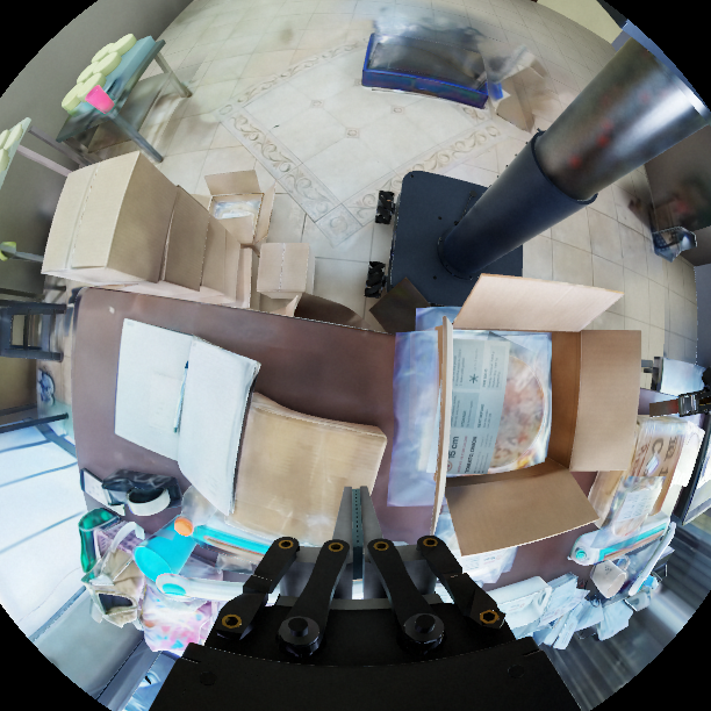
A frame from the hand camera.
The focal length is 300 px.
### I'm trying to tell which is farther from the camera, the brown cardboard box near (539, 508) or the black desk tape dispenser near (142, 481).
The black desk tape dispenser

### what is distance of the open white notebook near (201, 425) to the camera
~41.1 cm

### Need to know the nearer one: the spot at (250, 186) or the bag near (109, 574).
The bag near (109, 574)

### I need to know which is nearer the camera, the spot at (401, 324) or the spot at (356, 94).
The spot at (401, 324)

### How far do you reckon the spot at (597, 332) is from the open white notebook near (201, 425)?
~55.3 cm

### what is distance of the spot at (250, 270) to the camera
~103.1 cm

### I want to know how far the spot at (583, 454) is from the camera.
~26.8 cm

